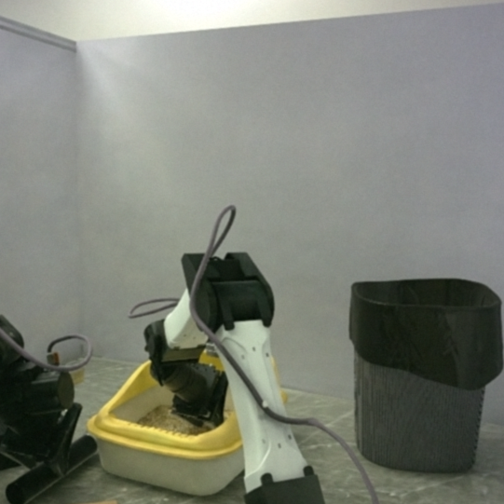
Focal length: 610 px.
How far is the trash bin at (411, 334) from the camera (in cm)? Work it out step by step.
Real span ≈ 25.9 cm
Edge pixels: (349, 334), (501, 334)
Span in the image = 501 - 349 = 152 px
Depth = focal length · real span / span in the image = 610 · 25.9 / 152 = 103.9 cm
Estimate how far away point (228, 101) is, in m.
1.49
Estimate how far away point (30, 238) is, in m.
1.55
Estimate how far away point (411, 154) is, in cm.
132.9
